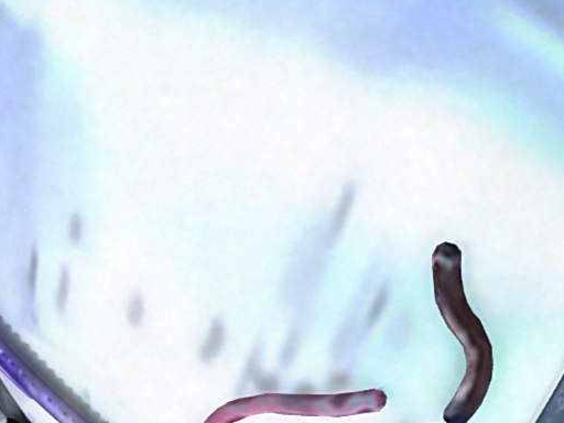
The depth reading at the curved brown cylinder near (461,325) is ten centimetres.
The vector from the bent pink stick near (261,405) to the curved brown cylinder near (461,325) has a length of five centimetres.
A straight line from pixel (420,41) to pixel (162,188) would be seven centimetres long.
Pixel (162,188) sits eleven centimetres from the camera.
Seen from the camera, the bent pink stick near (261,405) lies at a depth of eleven centimetres.
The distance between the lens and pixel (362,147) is ten centimetres.
